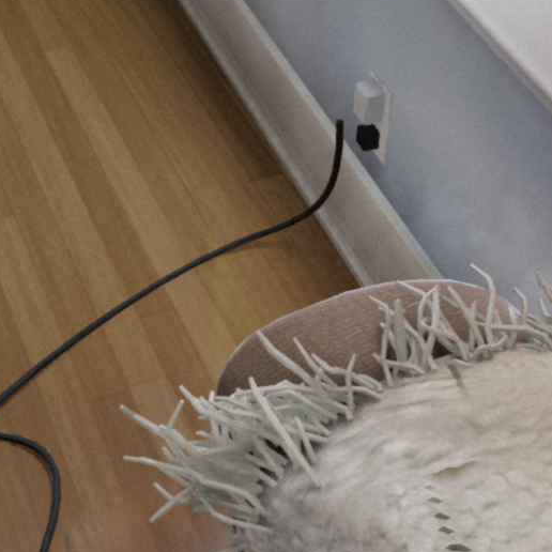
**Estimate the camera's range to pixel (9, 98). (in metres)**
2.19 meters

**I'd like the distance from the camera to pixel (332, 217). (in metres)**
1.90 meters

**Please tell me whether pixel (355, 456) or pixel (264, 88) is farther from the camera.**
Pixel (264, 88)

